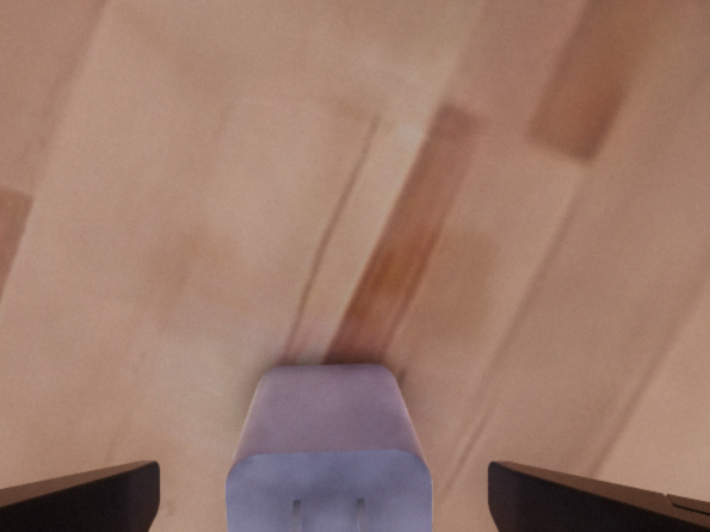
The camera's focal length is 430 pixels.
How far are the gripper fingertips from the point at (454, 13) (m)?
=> Roughly 0.120 m
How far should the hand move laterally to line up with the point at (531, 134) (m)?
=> 0.058 m right
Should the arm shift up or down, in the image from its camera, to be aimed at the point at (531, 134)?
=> Up
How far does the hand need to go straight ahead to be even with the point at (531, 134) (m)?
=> Roughly 0.028 m
